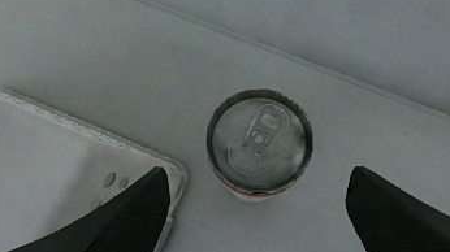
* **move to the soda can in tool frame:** 0.3 inches left / 0.5 inches up / 0.7 inches forward
